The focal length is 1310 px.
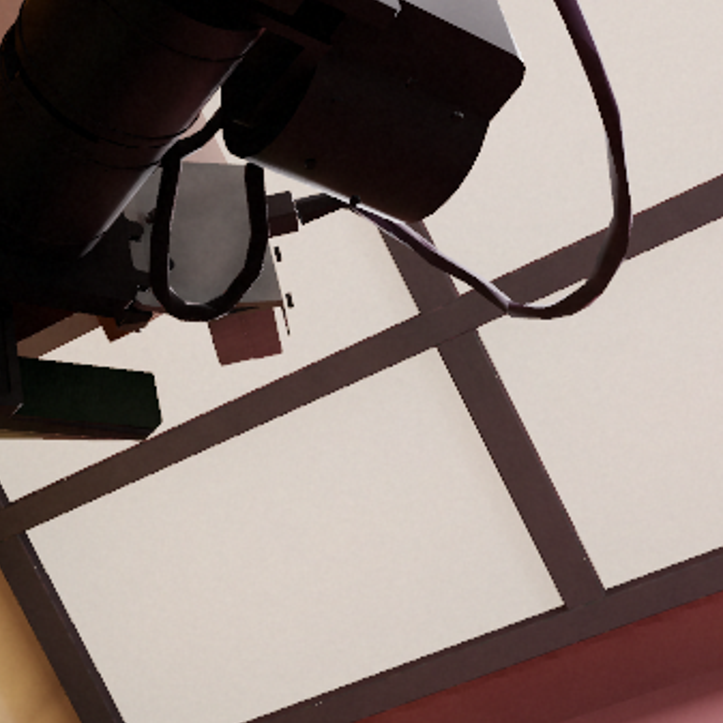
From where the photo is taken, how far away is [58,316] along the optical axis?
154.2cm

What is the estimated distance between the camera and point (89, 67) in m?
0.33

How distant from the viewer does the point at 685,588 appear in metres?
1.91

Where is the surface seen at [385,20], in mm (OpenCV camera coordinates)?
(6, -88, 337)

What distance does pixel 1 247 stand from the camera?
38.0 centimetres

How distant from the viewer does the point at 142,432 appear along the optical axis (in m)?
0.41

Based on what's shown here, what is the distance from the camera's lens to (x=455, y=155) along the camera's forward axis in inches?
14.75

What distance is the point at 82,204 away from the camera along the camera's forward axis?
1.211ft

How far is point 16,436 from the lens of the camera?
40.2 centimetres

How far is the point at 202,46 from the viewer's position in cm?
32.7
